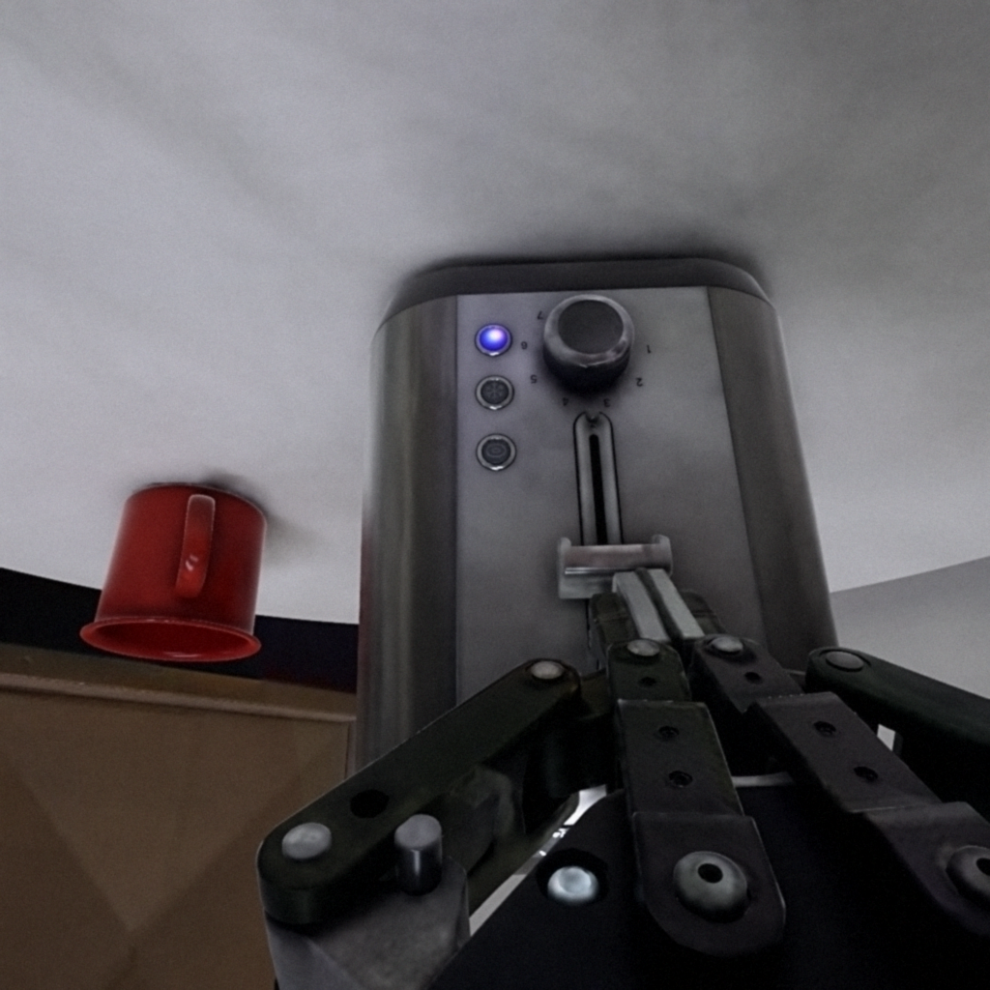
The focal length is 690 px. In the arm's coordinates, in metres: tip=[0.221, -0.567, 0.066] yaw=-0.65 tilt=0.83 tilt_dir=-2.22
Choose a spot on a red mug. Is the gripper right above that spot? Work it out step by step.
Red mug: at (194, 560)
Where the gripper would land: (632, 583)
Offset right in the image ≈ -0.184 m
Offset up in the image ≈ -0.159 m (as if seen from straight overhead; perspective puts the point's pixel above the landing spot)
Image right, in the arm's axes = (cos(yaw), sin(yaw)) = (cos(-0.65), sin(-0.65)) = (0.796, -0.605)
Image up, in the arm's axes = (-sin(yaw), cos(yaw)) = (0.605, 0.796)
Move = offset right * image right + offset up * image up = -0.184 * (0.796, -0.605) + (-0.159) * (0.605, 0.796) = (-0.243, -0.015) m
Goal = tip + move = (0.221, -0.567) + (-0.243, -0.015) = (-0.022, -0.582) m
Distance to move = sqrt((-0.243)^2 + (-0.015)^2) = 0.243 m
Lined up (within 0.02 m)? 0.243 >= 0.02, so no
